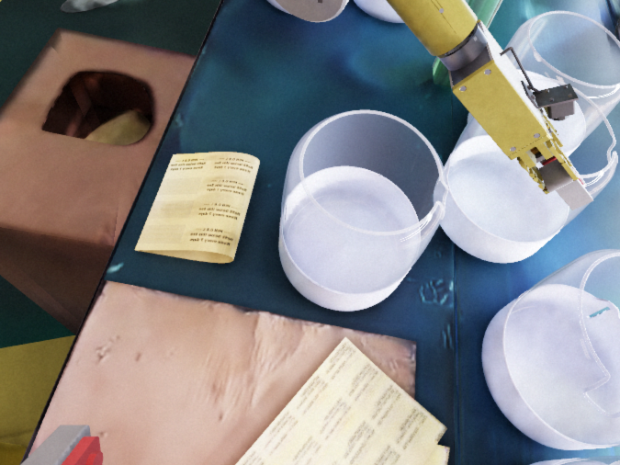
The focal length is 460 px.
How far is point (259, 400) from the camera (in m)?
0.51
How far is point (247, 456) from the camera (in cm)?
47.6
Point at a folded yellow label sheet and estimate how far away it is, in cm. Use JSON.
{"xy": [219, 198], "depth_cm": 59.7}
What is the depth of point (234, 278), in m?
0.58
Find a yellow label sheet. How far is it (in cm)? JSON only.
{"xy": [324, 460], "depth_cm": 48.2}
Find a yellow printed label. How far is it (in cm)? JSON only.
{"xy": [158, 210], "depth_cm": 60.3}
